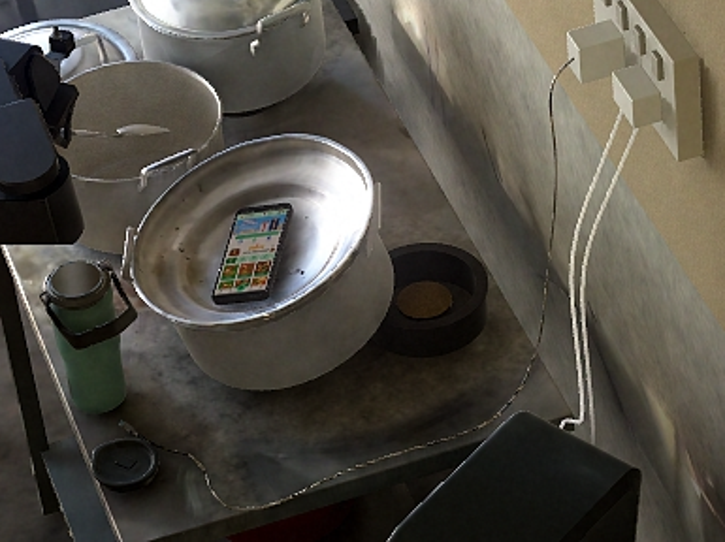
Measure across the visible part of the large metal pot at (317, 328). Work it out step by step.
True size: about 28.0 cm
Edge pixels: (205, 373), (387, 254)
Size in pixels = sqrt((387 - 205)^2 + (373 - 254)^2) = 217 px
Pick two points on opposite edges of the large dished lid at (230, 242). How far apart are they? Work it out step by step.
True size: about 33.5 cm
Edge pixels: (137, 289), (370, 173)
Size in pixels = sqrt((370 - 137)^2 + (289 - 173)^2) = 260 px
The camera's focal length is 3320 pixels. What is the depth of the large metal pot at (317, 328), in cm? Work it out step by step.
Distance = focal length * true size / size in pixels = 3320 * 28.0 / 217 = 428.4 cm
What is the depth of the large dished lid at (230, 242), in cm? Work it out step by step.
Distance = focal length * true size / size in pixels = 3320 * 33.5 / 260 = 427.8 cm
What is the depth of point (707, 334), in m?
3.844
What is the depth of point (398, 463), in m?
4.147
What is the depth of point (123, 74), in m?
4.646
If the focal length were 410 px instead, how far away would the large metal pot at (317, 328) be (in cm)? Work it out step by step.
Distance = focal length * true size / size in pixels = 410 * 28.0 / 217 = 52.9 cm
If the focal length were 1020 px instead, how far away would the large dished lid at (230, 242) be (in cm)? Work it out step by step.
Distance = focal length * true size / size in pixels = 1020 * 33.5 / 260 = 131.4 cm
